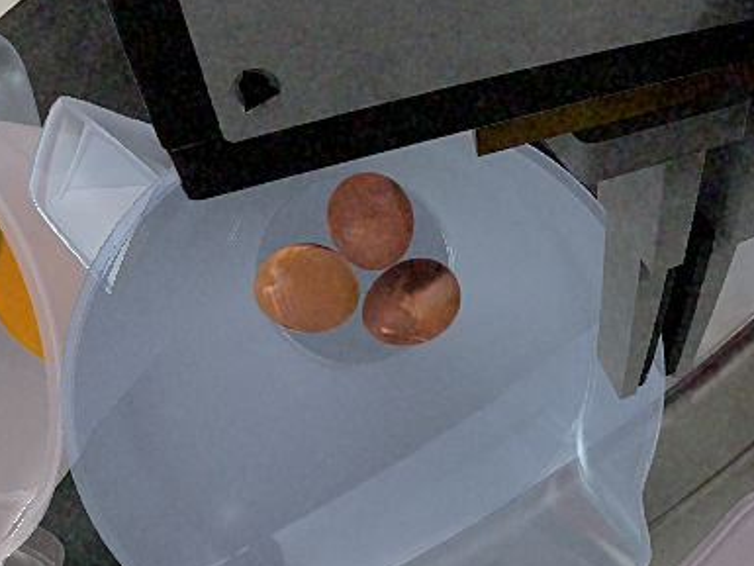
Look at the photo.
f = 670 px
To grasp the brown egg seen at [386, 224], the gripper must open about 0.04 m.
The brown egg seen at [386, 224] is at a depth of 0.30 m.
